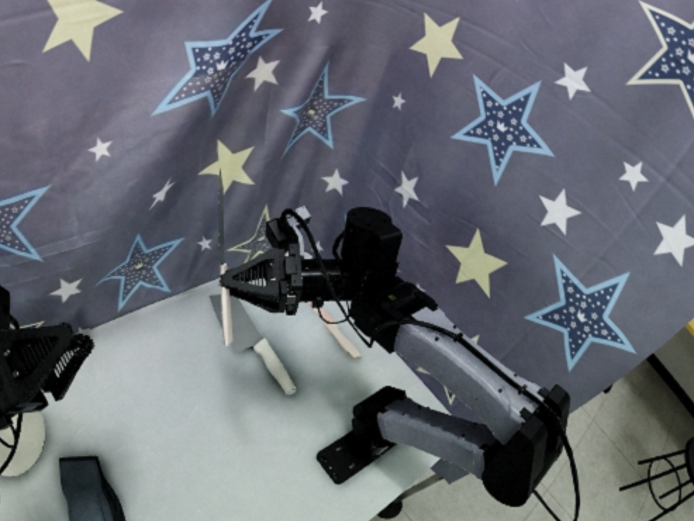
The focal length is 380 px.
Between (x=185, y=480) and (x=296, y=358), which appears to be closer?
(x=185, y=480)

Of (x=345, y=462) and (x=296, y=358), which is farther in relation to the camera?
(x=296, y=358)

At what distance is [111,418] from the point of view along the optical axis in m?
0.553

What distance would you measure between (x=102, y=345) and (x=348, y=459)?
52.4 cm

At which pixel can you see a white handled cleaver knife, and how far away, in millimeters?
[244, 340], 736 millimeters

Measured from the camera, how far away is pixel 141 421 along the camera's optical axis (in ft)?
1.865

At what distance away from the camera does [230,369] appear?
2.267ft

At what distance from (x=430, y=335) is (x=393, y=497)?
0.374m

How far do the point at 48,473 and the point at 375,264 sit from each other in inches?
25.56

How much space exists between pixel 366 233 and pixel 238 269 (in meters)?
0.170

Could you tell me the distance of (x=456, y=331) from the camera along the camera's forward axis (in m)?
0.427

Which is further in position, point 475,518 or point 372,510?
point 475,518

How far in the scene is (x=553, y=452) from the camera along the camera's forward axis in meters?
0.359

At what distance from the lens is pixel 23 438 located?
0.409 m

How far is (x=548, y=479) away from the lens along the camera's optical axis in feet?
4.561

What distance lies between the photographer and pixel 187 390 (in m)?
0.637

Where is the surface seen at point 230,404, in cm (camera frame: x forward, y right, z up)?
(64.1, -21.6, -25.7)

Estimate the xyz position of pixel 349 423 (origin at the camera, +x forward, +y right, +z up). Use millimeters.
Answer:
(674, 2, -304)

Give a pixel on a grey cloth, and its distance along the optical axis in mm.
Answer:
[97, 518], 402 mm
